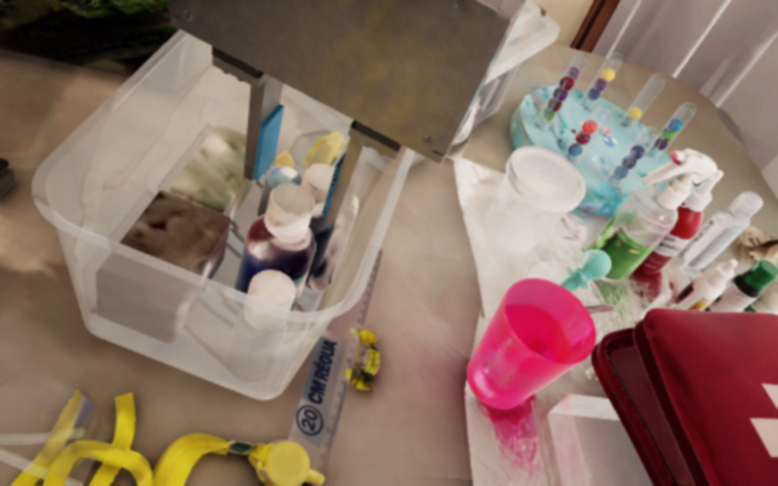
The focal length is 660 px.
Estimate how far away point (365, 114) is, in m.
0.299
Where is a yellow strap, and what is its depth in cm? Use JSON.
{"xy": [270, 464], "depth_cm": 38.5}
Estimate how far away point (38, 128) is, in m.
0.510
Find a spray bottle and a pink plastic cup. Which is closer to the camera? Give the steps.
Spray bottle: pixel (632, 231), depth ≈ 55.4 cm
Pink plastic cup: pixel (536, 315), depth ≈ 46.0 cm
Comparison: 46.0 < 55.4
Answer: pink plastic cup
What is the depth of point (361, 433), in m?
0.427
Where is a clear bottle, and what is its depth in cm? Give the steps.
Position in the image: (706, 252)
Edges: (683, 267), (733, 217)
Apparent size = sqrt((733 - 683)^2 + (267 - 217)^2) = 71 px
True size ≈ 6.8 cm
Depth = focal length * true size / apparent size = 660 * 6.8 / 71 = 63.2 cm
